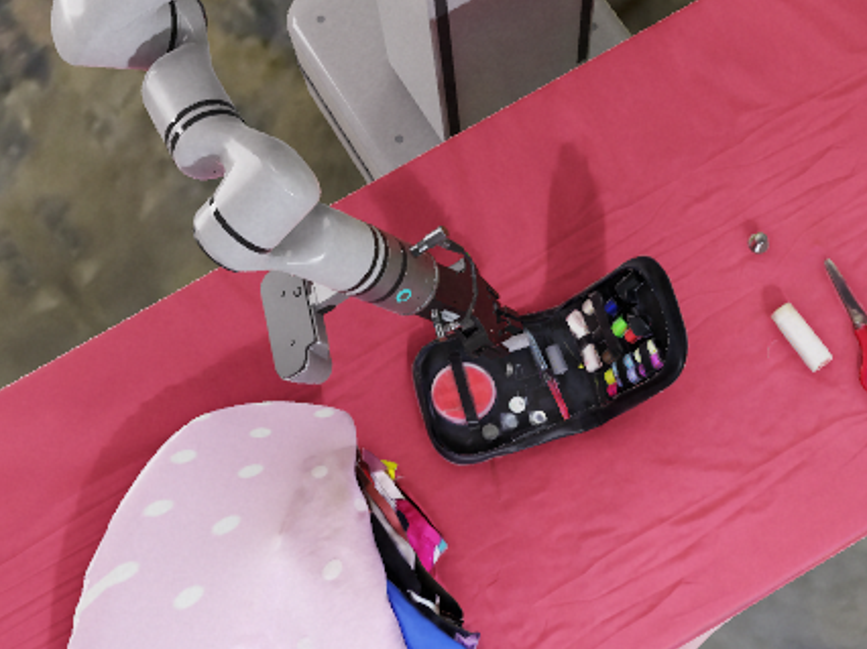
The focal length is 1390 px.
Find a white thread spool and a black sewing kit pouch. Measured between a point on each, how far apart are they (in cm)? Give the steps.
White thread spool: at (808, 348), depth ≈ 123.6 cm
Black sewing kit pouch: at (603, 336), depth ≈ 122.1 cm
Difference in the image plane ≈ 18.5 cm
Depth difference = 123.6 - 122.1 = 1.5 cm
Total distance = √(difference in the image plane² + depth difference²) = √(18.5² + 1.5²) = 18.6 cm
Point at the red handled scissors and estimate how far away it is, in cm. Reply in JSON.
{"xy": [861, 320], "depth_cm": 125.6}
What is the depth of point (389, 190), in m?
1.33
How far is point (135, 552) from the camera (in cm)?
118.3
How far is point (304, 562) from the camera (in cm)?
113.2
